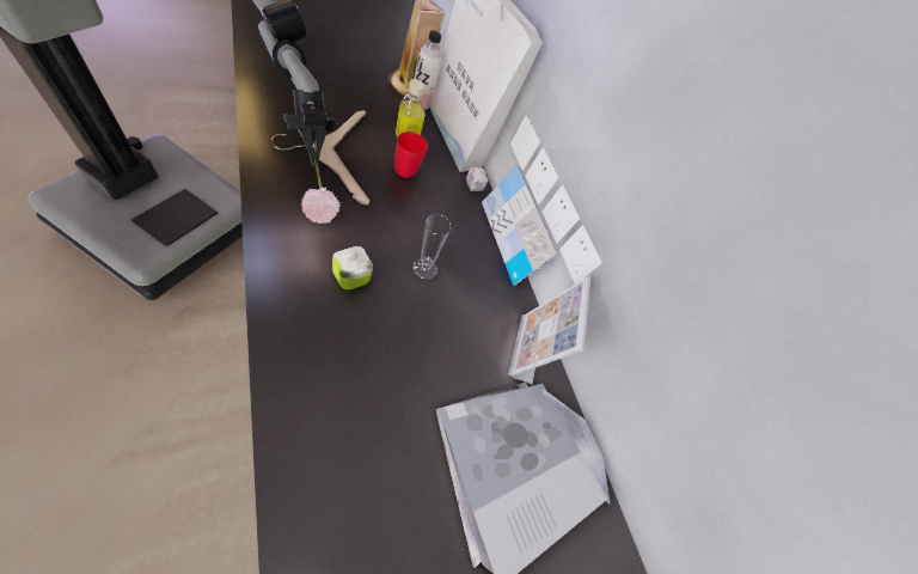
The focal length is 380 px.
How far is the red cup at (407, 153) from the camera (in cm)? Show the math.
Physical size ≈ 10.5 cm
Endpoints: (401, 175), (415, 132)
Size in the image = √((415 − 401)² + (175 − 132)²) = 45 px
Distance from the camera = focal length × physical size / size in the image = 380 × 10.5 / 45 = 88.7 cm
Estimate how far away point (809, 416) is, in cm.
42.9
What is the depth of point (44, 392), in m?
1.124
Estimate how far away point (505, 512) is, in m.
0.633
